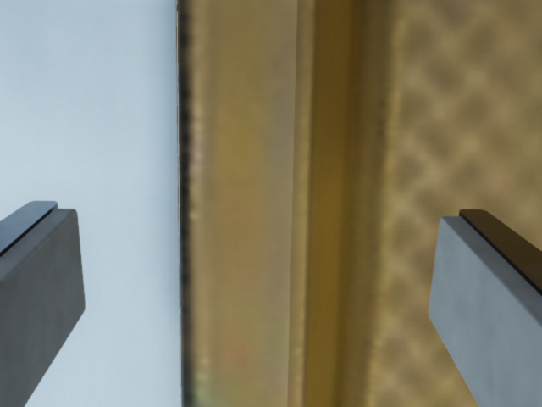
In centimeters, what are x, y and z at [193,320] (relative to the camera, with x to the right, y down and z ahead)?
(-1.5, 2.3, 11.0)

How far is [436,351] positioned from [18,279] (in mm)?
108

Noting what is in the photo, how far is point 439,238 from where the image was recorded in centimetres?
8.5

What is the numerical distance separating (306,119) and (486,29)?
5.6cm

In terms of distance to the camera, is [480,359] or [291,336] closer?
[480,359]

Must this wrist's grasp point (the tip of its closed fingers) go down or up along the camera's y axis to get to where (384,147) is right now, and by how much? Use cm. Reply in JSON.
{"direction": "up", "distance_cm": 2.3}

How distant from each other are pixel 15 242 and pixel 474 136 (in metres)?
0.102

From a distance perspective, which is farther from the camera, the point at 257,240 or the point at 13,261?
the point at 257,240

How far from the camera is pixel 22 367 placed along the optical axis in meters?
0.066

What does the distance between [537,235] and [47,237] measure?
0.112 meters

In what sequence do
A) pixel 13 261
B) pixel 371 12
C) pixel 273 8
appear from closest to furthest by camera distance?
pixel 13 261
pixel 273 8
pixel 371 12

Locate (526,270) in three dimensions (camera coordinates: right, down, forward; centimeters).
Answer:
(3.0, 0.8, 6.5)

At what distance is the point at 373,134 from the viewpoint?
0.131 m

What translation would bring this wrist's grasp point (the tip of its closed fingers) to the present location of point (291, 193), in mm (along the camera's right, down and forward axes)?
(6, -11, 13)

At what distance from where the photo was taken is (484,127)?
0.427 feet

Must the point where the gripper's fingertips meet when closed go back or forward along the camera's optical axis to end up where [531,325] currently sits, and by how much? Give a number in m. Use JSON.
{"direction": "back", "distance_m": 0.032}

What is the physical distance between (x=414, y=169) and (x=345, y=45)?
3.4cm

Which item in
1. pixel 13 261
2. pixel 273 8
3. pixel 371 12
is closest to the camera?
pixel 13 261

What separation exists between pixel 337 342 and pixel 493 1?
87mm

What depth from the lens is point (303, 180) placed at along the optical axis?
10.2 cm

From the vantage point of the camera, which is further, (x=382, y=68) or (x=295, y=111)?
(x=382, y=68)

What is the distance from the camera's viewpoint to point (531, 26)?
0.413 ft

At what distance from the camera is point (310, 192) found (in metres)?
0.105

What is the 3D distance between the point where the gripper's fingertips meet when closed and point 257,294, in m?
0.020

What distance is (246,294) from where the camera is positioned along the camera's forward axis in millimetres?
106

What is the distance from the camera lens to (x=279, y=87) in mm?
98

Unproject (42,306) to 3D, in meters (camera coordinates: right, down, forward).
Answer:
(-0.030, 0.013, 0.072)
